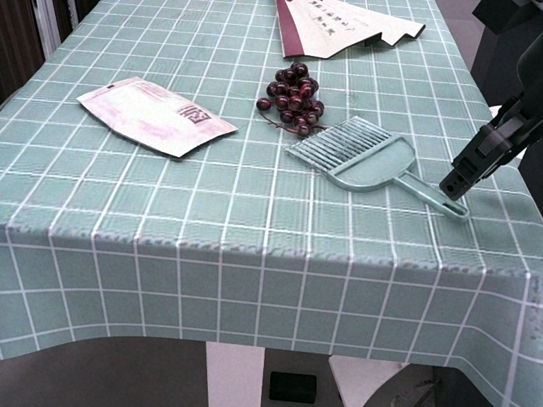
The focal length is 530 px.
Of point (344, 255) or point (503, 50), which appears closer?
point (344, 255)

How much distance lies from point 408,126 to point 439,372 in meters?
0.715

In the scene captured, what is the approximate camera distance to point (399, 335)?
52.1cm

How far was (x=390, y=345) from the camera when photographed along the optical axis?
53.3cm

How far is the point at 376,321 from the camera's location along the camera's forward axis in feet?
1.678

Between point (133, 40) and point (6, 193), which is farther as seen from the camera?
point (133, 40)

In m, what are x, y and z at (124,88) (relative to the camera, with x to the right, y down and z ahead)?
(-0.179, -0.140, 0.646)

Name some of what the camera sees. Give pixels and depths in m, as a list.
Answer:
- black rectangular block [296,388]: 1.120 m
- light green utensil [366,178]: 0.551 m
- folding hand fan [301,19]: 0.853 m

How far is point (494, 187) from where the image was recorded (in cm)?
55.9

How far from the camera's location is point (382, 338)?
1.725ft

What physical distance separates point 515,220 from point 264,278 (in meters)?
0.250

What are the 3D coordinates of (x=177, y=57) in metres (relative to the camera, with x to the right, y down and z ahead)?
(-0.133, -0.207, 0.755)

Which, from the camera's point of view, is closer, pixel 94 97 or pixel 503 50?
pixel 94 97

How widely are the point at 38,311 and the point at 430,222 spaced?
387 millimetres

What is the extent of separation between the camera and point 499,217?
1.710 ft

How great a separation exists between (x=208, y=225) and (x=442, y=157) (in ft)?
0.915

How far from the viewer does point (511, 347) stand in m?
0.482

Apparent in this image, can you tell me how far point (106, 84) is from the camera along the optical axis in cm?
68.4
